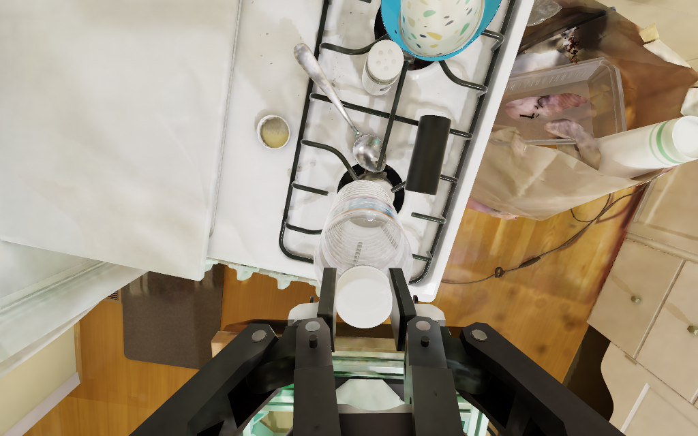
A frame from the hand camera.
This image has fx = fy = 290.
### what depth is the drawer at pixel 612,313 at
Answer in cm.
138.0

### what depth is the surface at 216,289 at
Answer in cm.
146.8

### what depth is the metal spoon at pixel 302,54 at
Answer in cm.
31.9

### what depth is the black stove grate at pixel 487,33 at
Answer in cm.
33.7

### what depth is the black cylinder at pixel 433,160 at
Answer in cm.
33.5

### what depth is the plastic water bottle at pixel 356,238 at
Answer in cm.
15.7

